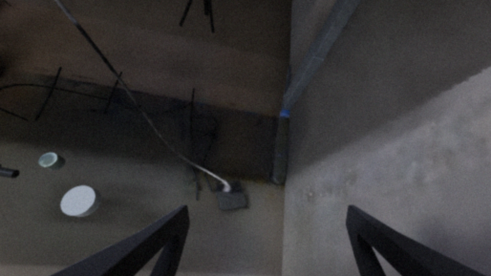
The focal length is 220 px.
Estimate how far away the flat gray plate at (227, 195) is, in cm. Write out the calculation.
Actual size ~ 9.8 cm
Endpoints: (216, 198), (243, 192)
Apparent size = sqrt((243 - 216)**2 + (198 - 192)**2) = 28 px
Distance = focal length * actual size / apparent size = 220 * 9.8 / 28 = 77.0 cm
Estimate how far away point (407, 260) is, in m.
0.07
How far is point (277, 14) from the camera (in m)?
1.42
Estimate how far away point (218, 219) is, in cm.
79.1
